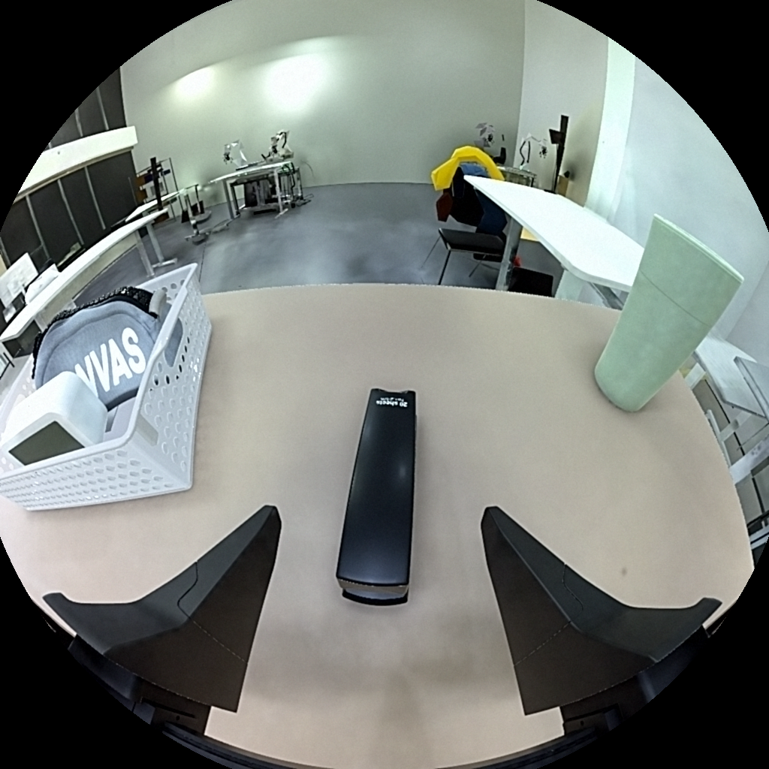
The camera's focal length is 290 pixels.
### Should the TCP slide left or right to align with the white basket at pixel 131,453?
Left.

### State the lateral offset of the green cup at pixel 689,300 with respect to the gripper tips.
Right 20.2 centimeters.

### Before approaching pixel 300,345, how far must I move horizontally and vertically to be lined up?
Left 7.5 centimeters, up 1.8 centimeters.

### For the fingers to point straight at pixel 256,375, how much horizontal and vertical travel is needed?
Left 10.7 centimeters, up 0.0 centimeters.

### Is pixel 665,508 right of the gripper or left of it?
Right.

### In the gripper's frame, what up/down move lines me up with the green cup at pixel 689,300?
Up 8.9 centimeters.

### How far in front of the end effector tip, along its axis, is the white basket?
2.2 centimeters.

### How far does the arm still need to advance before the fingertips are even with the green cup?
5.1 centimeters.

